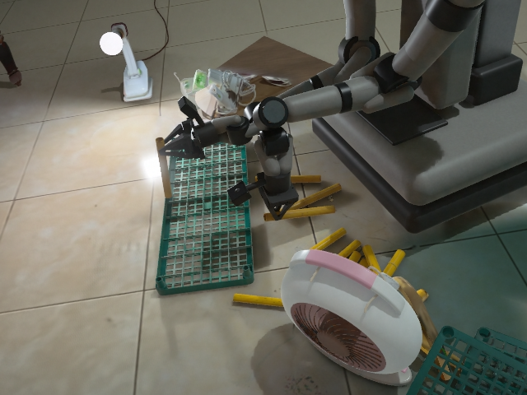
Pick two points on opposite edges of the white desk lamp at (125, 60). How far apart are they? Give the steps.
Actual size: about 26.0 cm
Opposite edges: (111, 27), (142, 99)
Apparent size = sqrt((142 - 111)^2 + (99 - 27)^2) = 78 px
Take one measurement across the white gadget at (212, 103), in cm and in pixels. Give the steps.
Actual size: about 8.4 cm
Opposite edges: (204, 111), (223, 94)
Apparent size = sqrt((223 - 204)^2 + (111 - 94)^2) = 25 px
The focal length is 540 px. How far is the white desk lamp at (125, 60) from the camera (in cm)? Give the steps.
Depth = focal length * actual size / apparent size = 540 * 26.0 / 78 = 180.0 cm
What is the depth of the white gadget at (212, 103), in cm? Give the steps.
Depth = focal length * actual size / apparent size = 540 * 8.4 / 25 = 181.4 cm
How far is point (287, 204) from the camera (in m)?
1.192
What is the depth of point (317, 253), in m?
0.911
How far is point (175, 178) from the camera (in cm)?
153.9
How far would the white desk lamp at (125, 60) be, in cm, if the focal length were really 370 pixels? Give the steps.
Depth = focal length * actual size / apparent size = 370 * 26.0 / 78 = 123.3 cm
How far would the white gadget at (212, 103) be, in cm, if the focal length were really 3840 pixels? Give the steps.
Depth = focal length * actual size / apparent size = 3840 * 8.4 / 25 = 1290.2 cm
